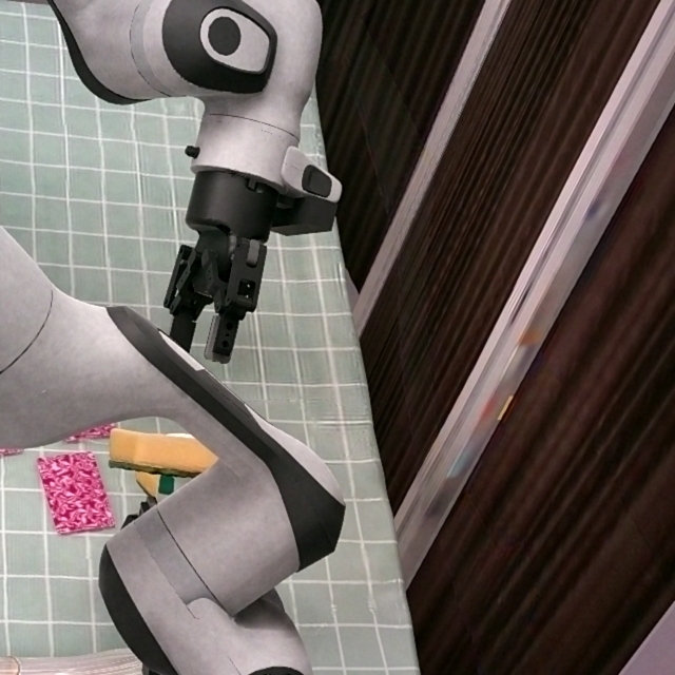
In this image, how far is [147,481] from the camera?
1.718m

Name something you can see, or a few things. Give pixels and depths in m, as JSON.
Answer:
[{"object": "playing card", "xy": [78, 488], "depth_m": 1.763}]

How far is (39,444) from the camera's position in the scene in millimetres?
1161

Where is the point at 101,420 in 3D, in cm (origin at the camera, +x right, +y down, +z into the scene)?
(-14.9, 5.2, 117.3)

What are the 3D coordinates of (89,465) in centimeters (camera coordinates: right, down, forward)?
(-23.9, 12.3, 178.3)

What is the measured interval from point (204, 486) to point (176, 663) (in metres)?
0.125

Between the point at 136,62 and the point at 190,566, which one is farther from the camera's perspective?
the point at 136,62

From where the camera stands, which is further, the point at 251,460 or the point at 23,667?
the point at 23,667

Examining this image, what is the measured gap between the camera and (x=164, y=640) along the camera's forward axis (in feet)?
4.196

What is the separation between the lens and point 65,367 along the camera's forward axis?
1140mm

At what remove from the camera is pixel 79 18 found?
63.00 inches

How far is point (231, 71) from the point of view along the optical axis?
154.2 cm

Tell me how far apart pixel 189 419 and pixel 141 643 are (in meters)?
0.180

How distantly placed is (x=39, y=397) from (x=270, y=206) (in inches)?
19.99

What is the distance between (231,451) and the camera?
124.1 cm

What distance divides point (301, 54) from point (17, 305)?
567 mm

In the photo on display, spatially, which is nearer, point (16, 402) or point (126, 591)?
point (16, 402)

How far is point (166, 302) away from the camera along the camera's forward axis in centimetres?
166.2
